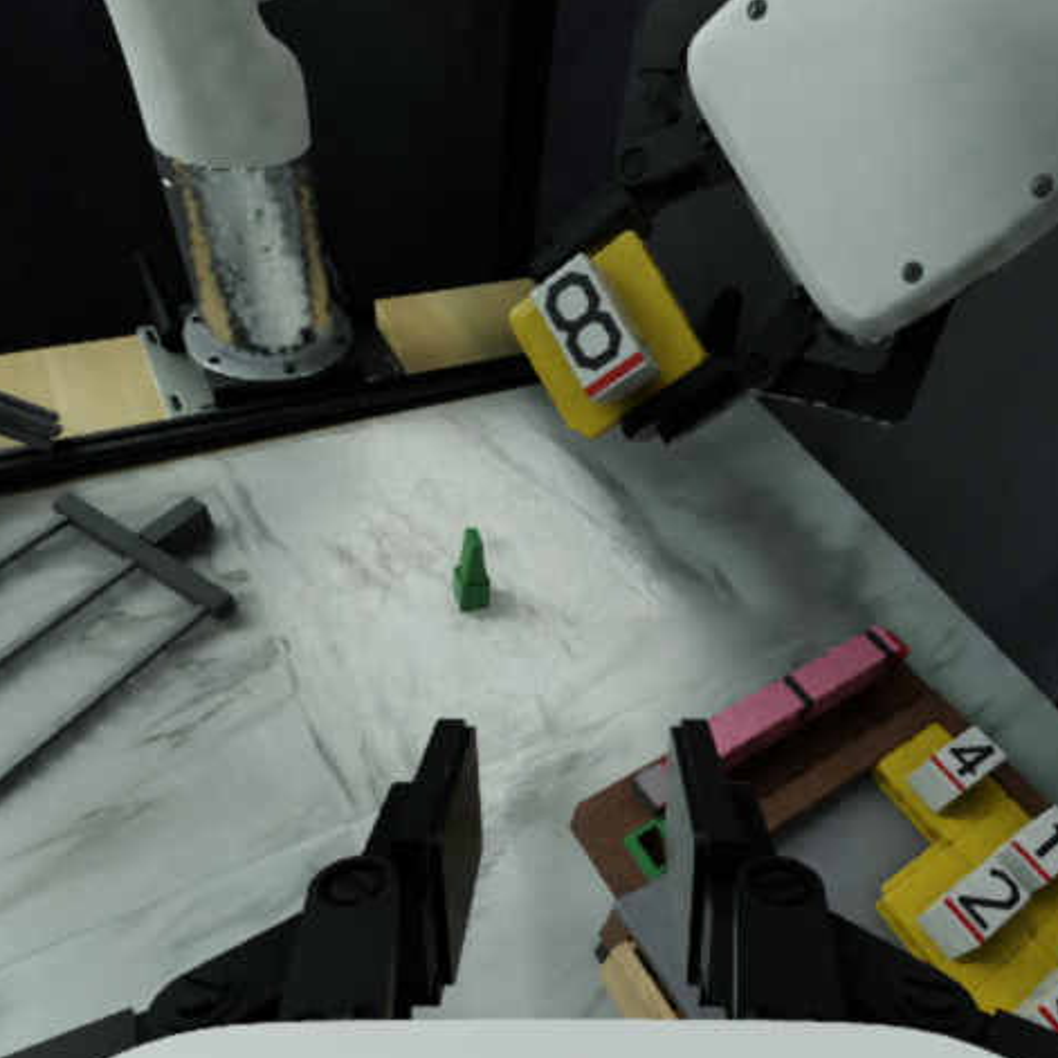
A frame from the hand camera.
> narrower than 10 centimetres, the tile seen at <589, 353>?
yes
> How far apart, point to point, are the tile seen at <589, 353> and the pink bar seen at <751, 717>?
about 19.2 centimetres
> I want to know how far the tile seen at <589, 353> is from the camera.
about 23.0 centimetres
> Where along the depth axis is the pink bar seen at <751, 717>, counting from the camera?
about 35.5 centimetres
